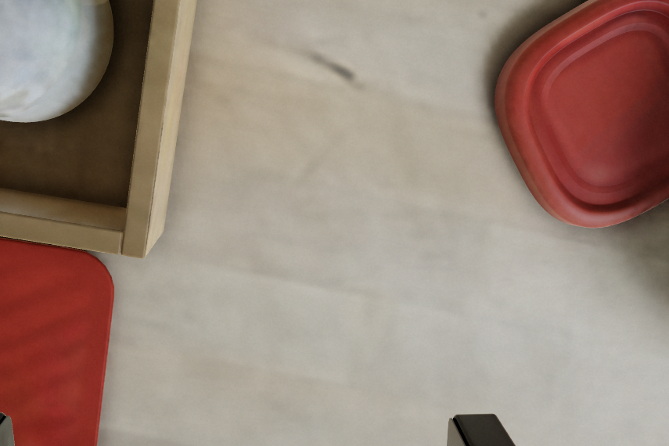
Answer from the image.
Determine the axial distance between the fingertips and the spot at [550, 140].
125 mm
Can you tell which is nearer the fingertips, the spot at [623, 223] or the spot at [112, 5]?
The spot at [112, 5]
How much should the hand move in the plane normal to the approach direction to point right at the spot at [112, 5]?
Left 42 mm; up 83 mm
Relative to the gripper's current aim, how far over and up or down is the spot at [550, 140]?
Right 96 mm; up 43 mm
